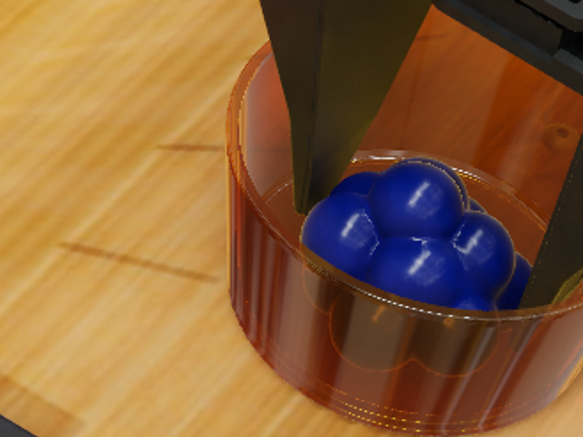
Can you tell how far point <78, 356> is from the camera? roughly 55.3 cm
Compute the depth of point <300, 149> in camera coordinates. roughly 55.8 cm
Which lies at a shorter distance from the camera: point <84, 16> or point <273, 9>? point <273, 9>
